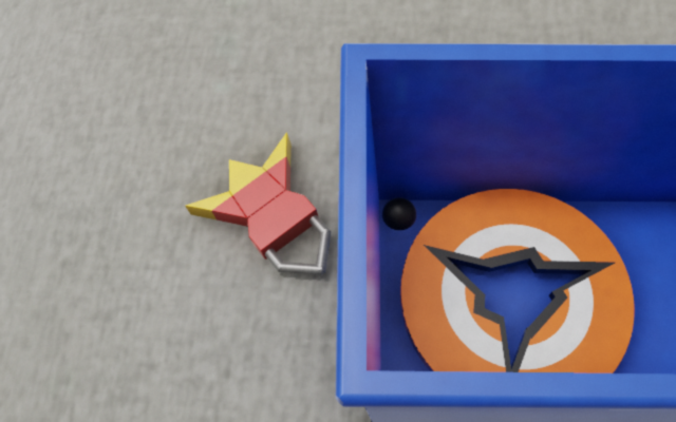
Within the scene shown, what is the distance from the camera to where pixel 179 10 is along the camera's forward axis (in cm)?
27.7

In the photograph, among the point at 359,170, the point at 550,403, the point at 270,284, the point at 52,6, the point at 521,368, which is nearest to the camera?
the point at 550,403

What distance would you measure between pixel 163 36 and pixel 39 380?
0.394 feet

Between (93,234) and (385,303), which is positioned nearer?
(385,303)

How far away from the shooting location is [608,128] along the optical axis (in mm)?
201

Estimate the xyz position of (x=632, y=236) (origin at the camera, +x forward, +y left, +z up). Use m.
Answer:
(0.226, -0.083, -0.007)

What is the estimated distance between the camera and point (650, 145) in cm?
20.7

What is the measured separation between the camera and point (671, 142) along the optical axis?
0.206m

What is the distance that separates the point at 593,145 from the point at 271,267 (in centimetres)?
9.4

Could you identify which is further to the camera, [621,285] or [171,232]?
[171,232]

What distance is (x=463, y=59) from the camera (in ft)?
0.591

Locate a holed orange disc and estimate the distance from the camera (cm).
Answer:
(605,306), 21.2 cm

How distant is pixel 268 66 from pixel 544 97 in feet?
0.337

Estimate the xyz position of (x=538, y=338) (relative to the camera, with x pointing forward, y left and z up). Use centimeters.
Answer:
(20.8, -5.2, -3.3)

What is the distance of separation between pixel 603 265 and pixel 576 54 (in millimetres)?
64

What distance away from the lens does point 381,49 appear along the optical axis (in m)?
0.182

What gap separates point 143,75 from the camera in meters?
0.266

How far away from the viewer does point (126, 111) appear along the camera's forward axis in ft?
0.855
